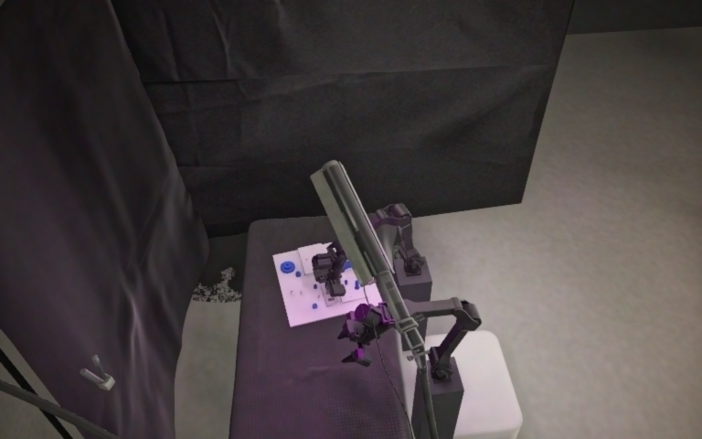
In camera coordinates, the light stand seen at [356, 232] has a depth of 1.6 m.
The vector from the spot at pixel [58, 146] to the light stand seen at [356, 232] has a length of 1.1 m.
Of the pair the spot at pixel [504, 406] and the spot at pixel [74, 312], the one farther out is the spot at pixel [504, 406].
